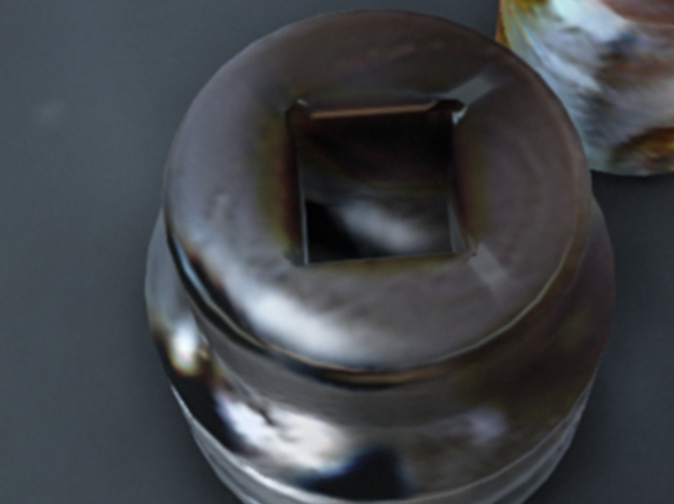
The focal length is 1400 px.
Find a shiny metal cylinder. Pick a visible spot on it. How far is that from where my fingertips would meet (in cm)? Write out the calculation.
Where the fingertips would meet: pixel (373, 202), depth ≈ 9.8 cm
Shiny metal cylinder: pixel (321, 371), depth ≈ 10.7 cm
Forward = object depth - fingertip depth = 10.7 - 9.8 = 0.9 cm
Right of the fingertips ≈ -0.5 cm
Down from the fingertips ≈ 1.2 cm
Straight-line distance = √(forward² + right² + down²) = √(0.9² + (-0.5)² + 1.2²) = 1.6 cm
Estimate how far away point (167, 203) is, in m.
0.112
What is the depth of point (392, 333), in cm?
10.8
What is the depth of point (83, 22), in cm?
16.2
